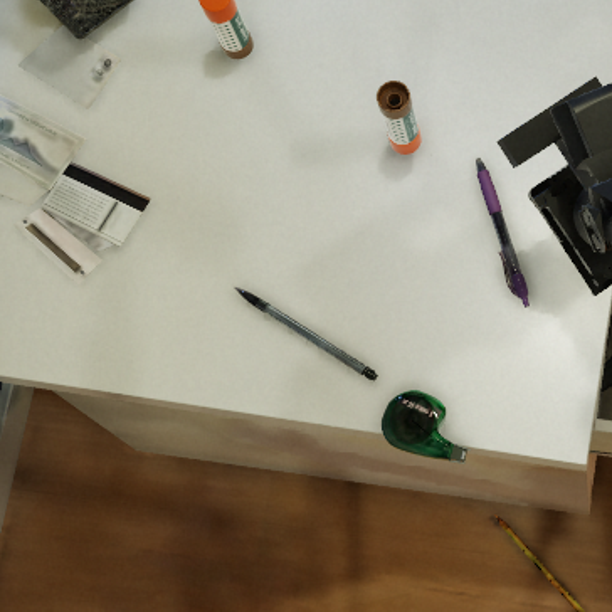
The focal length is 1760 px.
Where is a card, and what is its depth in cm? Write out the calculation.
Location: (111, 209)
Endpoints: (57, 182), (136, 223)
Apparent span = sqrt((136 - 57)^2 + (223 - 182)^2) = 89 px
Real span: about 8.3 cm
Distance = focal length * real span / apparent span = 1760 * 8.3 / 89 = 164.1 cm
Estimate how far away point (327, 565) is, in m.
2.20
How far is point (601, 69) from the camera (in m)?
1.59
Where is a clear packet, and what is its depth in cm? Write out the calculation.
Location: (64, 74)
Endpoints: (54, 88), (85, 37)
Apparent span = sqrt((85 - 54)^2 + (88 - 37)^2) = 60 px
Real span: about 5.6 cm
Distance = focal length * real span / apparent span = 1760 * 5.6 / 60 = 164.3 cm
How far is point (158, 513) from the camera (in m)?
2.23
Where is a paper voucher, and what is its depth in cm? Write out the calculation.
Location: (37, 143)
Endpoints: (14, 169), (43, 116)
Apparent span = sqrt((43 - 14)^2 + (169 - 116)^2) = 60 px
Real span: about 5.5 cm
Distance = focal length * real span / apparent span = 1760 * 5.5 / 60 = 161.3 cm
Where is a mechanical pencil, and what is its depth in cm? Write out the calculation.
Location: (332, 348)
Endpoints: (233, 287), (376, 378)
Apparent span = sqrt((376 - 233)^2 + (378 - 287)^2) = 169 px
Real span: about 15.1 cm
Distance = focal length * real span / apparent span = 1760 * 15.1 / 169 = 157.3 cm
